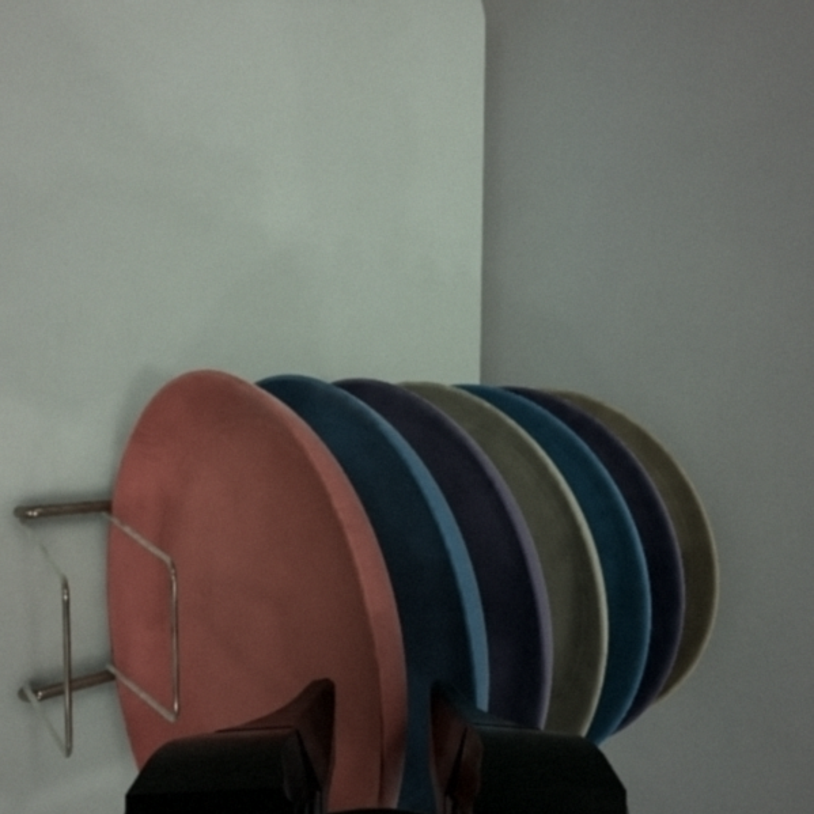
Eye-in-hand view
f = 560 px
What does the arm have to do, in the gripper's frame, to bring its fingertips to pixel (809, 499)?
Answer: It's 24 centimeters right, 4 centimeters up and 16 centimeters forward.
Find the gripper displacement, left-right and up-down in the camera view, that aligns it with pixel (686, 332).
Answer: 20 centimeters right and 15 centimeters up to line up with pixel (686, 332).
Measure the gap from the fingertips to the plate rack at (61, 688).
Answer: Looks like 18 centimeters.
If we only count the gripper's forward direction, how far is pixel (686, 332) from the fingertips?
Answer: 21 centimeters in the pointing direction.
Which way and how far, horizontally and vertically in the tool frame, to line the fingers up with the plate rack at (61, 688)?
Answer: Aligning the claw with the plate rack at (61, 688) in gripper coordinates takes 15 centimeters left and 4 centimeters down.
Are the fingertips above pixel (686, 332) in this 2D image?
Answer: No.
